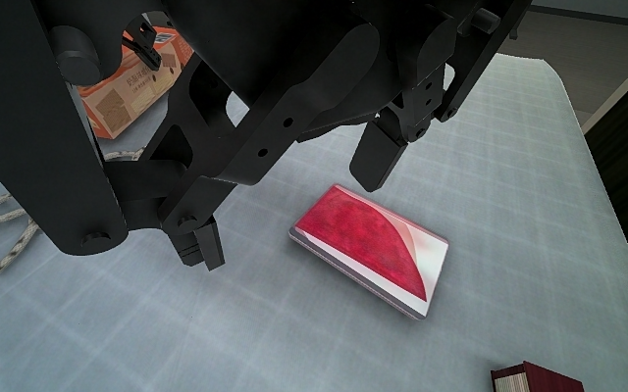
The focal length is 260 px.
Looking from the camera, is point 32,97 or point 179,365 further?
point 179,365

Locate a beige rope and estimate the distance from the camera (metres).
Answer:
(30, 232), 0.222 metres

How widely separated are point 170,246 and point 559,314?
32.4 centimetres

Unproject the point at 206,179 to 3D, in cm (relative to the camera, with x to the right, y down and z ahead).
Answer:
(-2.6, -0.4, 6.2)

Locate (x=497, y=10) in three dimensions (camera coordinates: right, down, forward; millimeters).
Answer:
(60, -61, 84)

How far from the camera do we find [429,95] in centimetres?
8.4

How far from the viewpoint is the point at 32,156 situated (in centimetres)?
3.8

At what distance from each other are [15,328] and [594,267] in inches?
18.27

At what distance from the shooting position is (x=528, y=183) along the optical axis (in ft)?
0.989

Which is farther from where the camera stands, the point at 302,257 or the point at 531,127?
the point at 531,127

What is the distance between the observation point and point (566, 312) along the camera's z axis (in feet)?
0.670

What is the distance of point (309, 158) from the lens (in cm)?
31.5

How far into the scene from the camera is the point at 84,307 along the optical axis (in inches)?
7.55

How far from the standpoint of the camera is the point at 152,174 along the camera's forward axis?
6.9 centimetres

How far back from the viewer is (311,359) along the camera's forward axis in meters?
0.176

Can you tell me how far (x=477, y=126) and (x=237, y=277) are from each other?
38.3 centimetres

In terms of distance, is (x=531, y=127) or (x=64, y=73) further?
(x=531, y=127)

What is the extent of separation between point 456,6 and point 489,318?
21.7 centimetres
